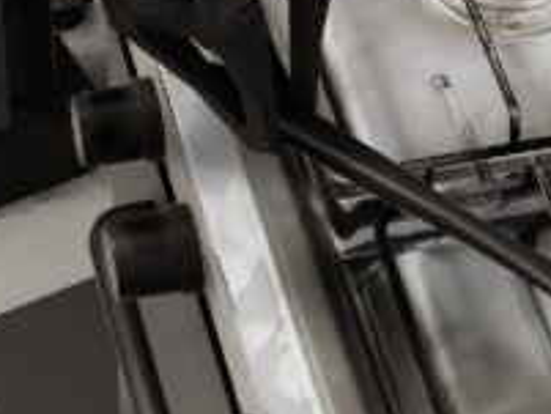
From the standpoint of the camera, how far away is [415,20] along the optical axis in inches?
47.61

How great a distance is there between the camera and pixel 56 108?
1995 millimetres

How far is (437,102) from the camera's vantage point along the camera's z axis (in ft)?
3.87

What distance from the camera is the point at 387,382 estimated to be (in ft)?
3.54

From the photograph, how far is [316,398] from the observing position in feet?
3.49

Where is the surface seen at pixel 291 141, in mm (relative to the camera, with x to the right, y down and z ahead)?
(6, -24, 1037)

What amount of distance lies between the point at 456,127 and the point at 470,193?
57 millimetres

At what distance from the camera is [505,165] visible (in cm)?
115.6

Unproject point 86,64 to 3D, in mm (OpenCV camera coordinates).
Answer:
(-145, -110, 2136)

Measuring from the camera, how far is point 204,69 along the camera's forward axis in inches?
40.82

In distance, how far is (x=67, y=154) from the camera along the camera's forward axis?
203.1cm

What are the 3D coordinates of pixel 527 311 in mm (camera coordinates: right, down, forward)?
(99, 41, 1107)

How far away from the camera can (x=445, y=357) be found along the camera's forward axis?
1091mm
